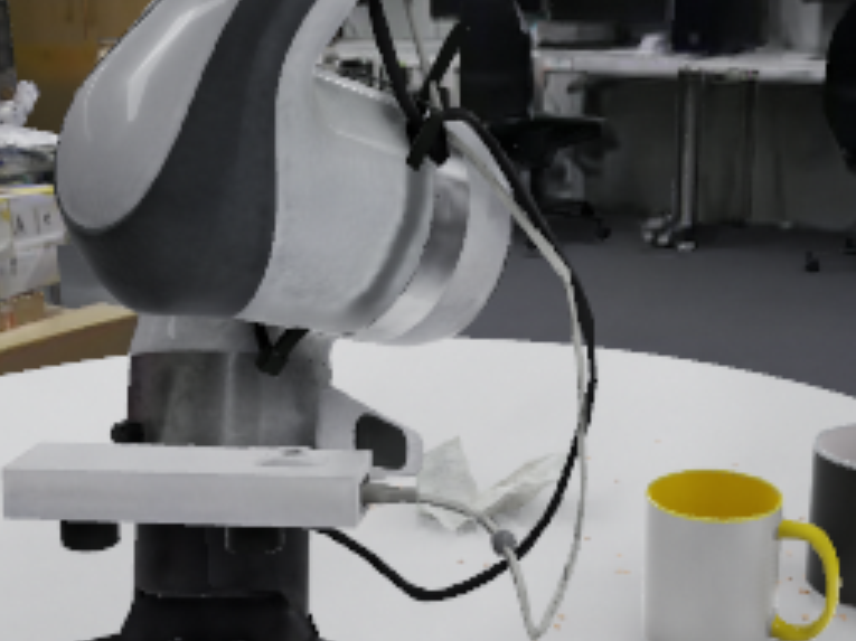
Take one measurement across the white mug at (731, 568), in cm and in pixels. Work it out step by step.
True size ≈ 11.2 cm
Endpoints: (645, 568), (839, 568)
Size in pixels = 839 - 645 = 194 px
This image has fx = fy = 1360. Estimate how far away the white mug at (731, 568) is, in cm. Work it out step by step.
Depth = focal length * true size / size in pixels = 1360 * 11.2 / 194 = 78.5 cm
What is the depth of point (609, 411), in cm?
126.6
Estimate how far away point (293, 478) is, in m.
0.49
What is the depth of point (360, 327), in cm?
51.7
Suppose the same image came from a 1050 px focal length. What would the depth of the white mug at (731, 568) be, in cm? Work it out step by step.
Depth = focal length * true size / size in pixels = 1050 * 11.2 / 194 = 60.6 cm
